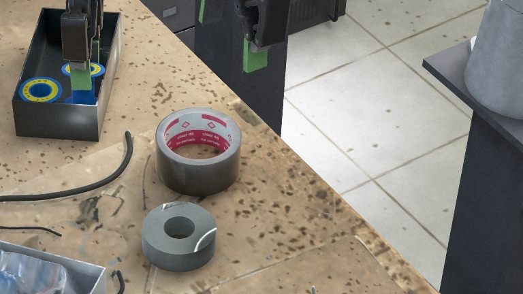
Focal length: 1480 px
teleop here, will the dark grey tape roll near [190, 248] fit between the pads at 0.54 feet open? yes
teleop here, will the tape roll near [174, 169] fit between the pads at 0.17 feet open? no
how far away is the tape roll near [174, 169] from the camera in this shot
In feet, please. roughly 5.4 feet
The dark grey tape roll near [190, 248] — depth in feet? roughly 5.2 feet
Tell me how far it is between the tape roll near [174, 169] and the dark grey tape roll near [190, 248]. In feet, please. roughly 0.4 feet
